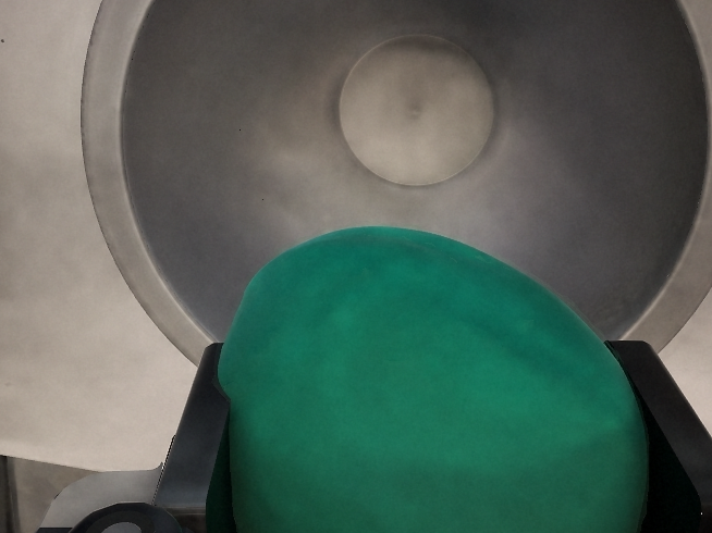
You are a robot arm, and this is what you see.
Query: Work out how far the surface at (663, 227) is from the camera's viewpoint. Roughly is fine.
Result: The camera is separated from the surface at (663, 227) by 20 centimetres.
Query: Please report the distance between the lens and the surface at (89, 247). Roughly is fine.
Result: The camera is separated from the surface at (89, 247) by 21 centimetres.
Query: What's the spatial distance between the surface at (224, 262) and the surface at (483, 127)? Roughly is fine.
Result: The segment joining the surface at (224, 262) and the surface at (483, 127) has a length of 9 centimetres.
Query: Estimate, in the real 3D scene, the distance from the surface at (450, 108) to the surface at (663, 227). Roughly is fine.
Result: Measured in 3D, the distance from the surface at (450, 108) to the surface at (663, 227) is 8 centimetres.
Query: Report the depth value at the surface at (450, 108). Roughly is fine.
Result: The depth of the surface at (450, 108) is 25 centimetres.
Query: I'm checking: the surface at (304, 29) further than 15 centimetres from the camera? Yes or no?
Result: Yes
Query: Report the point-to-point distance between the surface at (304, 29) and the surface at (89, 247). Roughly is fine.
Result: The surface at (304, 29) and the surface at (89, 247) sit about 9 centimetres from each other.
